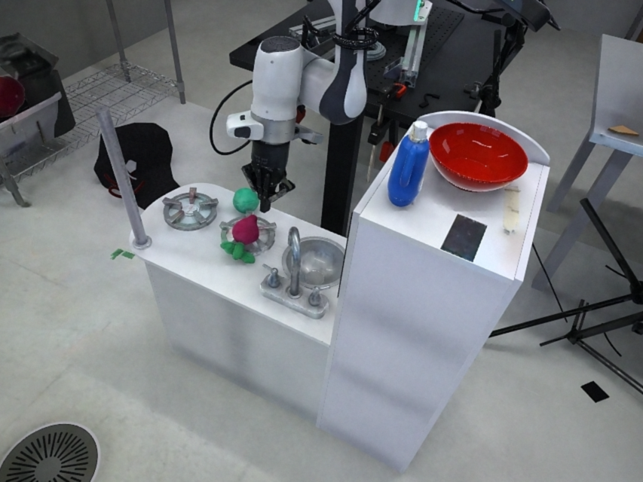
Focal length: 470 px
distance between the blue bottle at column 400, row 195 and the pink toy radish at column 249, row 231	49 cm
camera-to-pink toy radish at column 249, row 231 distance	109 cm
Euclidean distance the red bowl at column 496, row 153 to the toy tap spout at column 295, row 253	42 cm
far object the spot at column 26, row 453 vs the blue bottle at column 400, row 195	The spot at column 26, row 453
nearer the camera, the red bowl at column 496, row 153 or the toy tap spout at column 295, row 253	The red bowl
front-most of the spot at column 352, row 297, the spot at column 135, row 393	The spot at column 352, row 297
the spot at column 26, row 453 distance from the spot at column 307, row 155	148 cm
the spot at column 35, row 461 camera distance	119 cm
